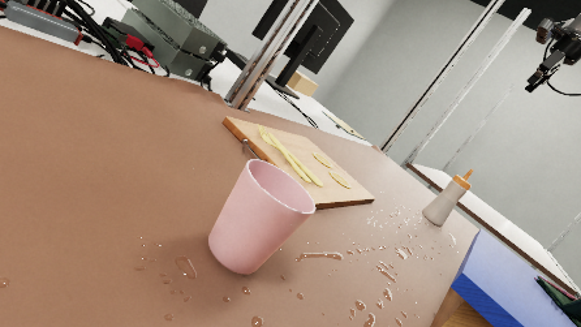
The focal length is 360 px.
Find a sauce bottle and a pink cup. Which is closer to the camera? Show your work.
Sauce bottle: pixel (439, 215), depth ≈ 107.0 cm
Pink cup: pixel (262, 226), depth ≈ 30.7 cm
Depths: 30.7 < 107.0
Closer: pink cup
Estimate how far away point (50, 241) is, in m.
0.240
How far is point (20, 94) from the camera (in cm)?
36.3
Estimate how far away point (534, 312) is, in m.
0.415
